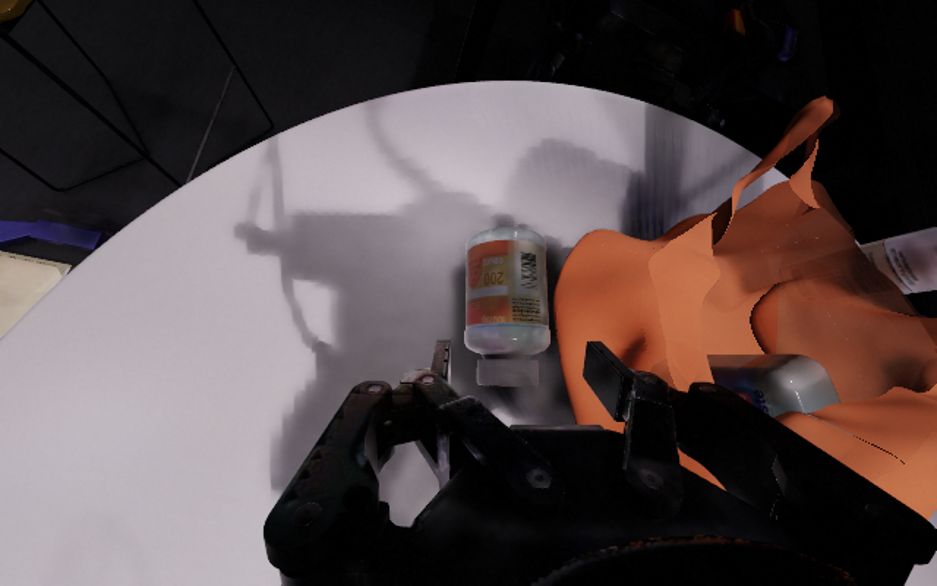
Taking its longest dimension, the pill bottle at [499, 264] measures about 3.2 inches.
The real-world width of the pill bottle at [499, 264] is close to 2.0 inches.
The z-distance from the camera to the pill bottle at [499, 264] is 7.6 inches.
